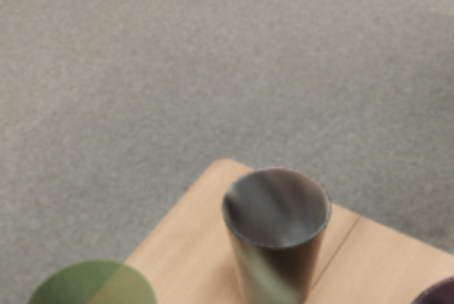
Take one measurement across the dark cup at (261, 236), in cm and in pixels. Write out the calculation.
True size ≈ 6.9 cm
Endpoints: (226, 227), (320, 252)
Apparent size = √((320 − 226)² + (252 − 227)²) = 97 px
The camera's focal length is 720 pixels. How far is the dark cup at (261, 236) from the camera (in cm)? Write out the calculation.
Distance = focal length × true size ÷ apparent size = 720 × 6.9 ÷ 97 = 51.2 cm
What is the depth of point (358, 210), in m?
1.219
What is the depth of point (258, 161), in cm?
130.7
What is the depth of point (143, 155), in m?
1.333
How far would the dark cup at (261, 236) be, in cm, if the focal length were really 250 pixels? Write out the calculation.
Distance = focal length × true size ÷ apparent size = 250 × 6.9 ÷ 97 = 17.8 cm
